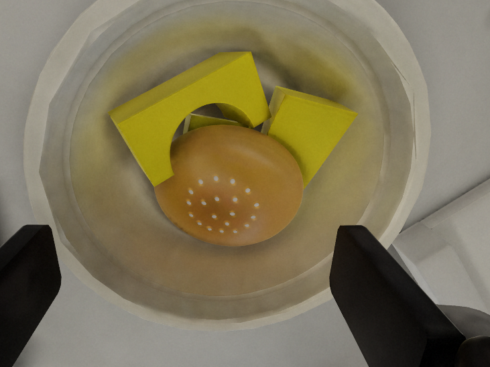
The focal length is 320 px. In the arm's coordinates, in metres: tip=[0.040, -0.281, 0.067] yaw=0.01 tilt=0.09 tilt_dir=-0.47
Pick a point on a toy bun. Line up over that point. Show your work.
Toy bun: pixel (248, 187)
Where the gripper would land: (189, 176)
Gap right in the picture ≈ 0.025 m
Gap up in the picture ≈ -0.004 m
Picture right, in the arm's axes = (cos(yaw), sin(yaw)) = (cos(0.01), sin(0.01)) = (1.000, 0.010)
Picture up, in the arm's axes = (-sin(yaw), cos(yaw)) = (-0.010, 1.000)
Move = gap right × picture right + gap up × picture up = 0.025 × (1.000, 0.010) + (-0.004) × (-0.010, 1.000) = (0.025, -0.004) m
Goal = tip + move = (0.040, -0.281) + (0.025, -0.004) = (0.065, -0.285) m
Distance to move = √(0.025² + (-0.004)²) = 0.025 m
Lined up to begin with (within 0.02 m)? 0.025 ≥ 0.02, so no
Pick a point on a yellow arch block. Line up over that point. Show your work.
Yellow arch block: pixel (186, 90)
Where the gripper would land: (189, 176)
Gap right in the picture ≈ -0.001 m
Gap up in the picture ≈ 0.038 m
Picture right, in the arm's axes = (cos(yaw), sin(yaw)) = (cos(0.01), sin(0.01)) = (1.000, 0.010)
Picture up, in the arm's axes = (-sin(yaw), cos(yaw)) = (-0.010, 1.000)
Move = gap right × picture right + gap up × picture up = -0.001 × (1.000, 0.010) + 0.038 × (-0.010, 1.000) = (-0.001, 0.038) m
Goal = tip + move = (0.040, -0.281) + (-0.001, 0.038) = (0.039, -0.243) m
Distance to move = √((-0.001)² + 0.038²) = 0.038 m
Lined up to begin with (within 0.02 m)? 0.038 ≥ 0.02, so no
